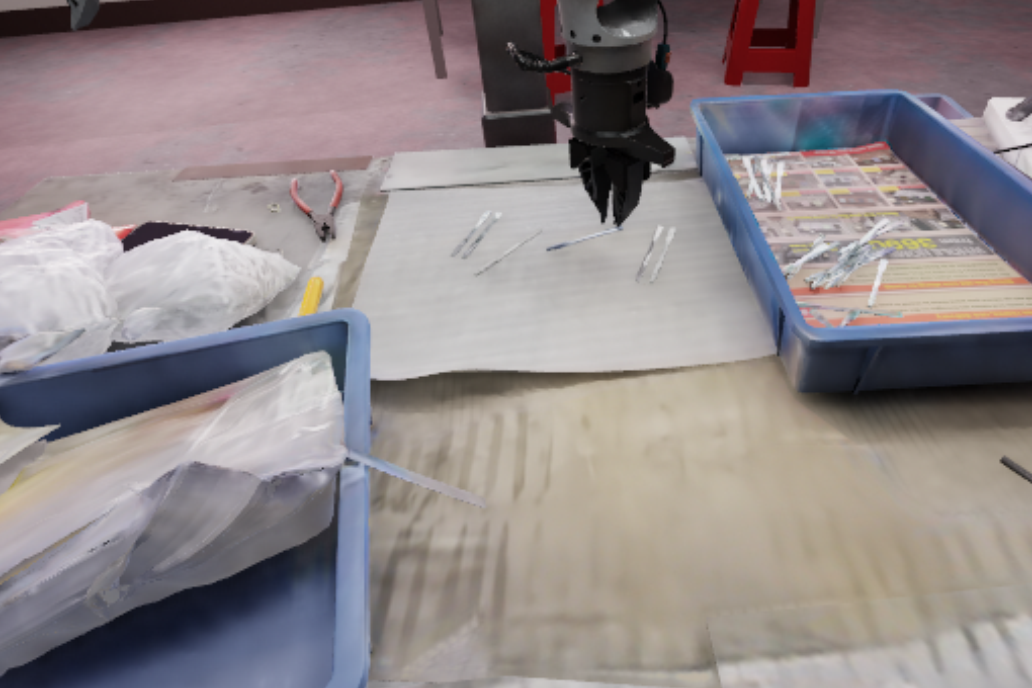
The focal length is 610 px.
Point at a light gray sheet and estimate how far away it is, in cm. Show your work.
Position in the image: (525, 318)
Edges: (358, 287), (742, 270)
Size in pixels = √((742 − 358)² + (287 − 270)²) = 384 px
Physical size ≈ 39.3 cm
Distance from the camera = focal length × physical size / size in pixels = 610 × 39.3 / 384 = 62.4 cm
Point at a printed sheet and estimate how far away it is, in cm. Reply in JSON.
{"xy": [954, 270], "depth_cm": 60.6}
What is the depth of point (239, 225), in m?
0.730
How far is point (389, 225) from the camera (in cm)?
71.4
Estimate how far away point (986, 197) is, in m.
0.642
